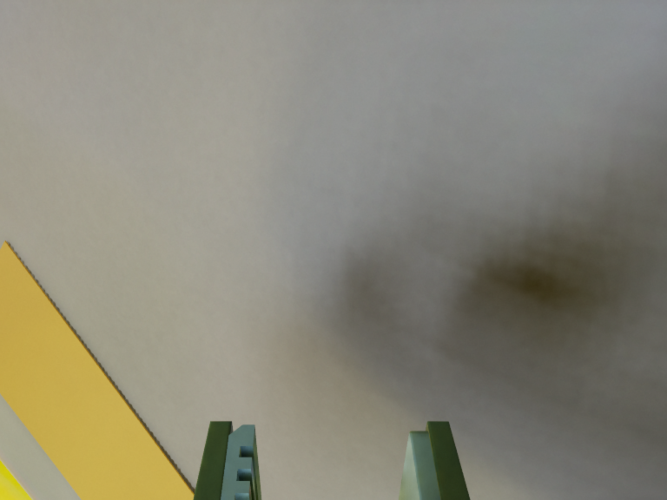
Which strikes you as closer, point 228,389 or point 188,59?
point 188,59

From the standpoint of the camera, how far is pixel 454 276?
161 millimetres

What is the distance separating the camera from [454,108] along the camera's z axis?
14.3 cm

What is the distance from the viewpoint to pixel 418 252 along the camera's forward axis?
0.163 metres

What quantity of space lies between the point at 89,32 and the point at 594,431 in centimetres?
19.0

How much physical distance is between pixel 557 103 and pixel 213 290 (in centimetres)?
12.9

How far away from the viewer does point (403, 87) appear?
147 mm

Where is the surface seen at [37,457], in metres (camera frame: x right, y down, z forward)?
(-0.175, 0.122, 0.354)

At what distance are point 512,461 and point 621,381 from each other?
1.68 inches

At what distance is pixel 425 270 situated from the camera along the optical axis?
0.539ft

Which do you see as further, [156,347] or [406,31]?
[156,347]

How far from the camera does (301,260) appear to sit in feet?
0.610

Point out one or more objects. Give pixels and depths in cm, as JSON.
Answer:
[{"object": "gold envelope", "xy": [63, 394], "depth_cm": 30.2}]

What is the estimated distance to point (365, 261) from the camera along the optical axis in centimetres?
17.4

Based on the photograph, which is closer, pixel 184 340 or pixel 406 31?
pixel 406 31

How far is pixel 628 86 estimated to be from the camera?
0.123m

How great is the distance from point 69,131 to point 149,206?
4.2 centimetres

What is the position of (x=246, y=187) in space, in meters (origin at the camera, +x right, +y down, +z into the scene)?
(-0.027, -0.019, 0.186)
